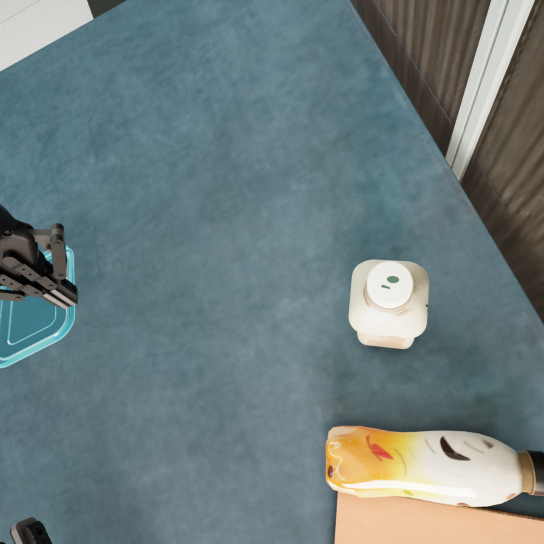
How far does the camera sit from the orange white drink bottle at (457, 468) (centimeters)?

Approx. 39.0cm

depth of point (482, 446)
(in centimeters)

Approx. 39.9cm

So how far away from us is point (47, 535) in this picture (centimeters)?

Approx. 35.3cm

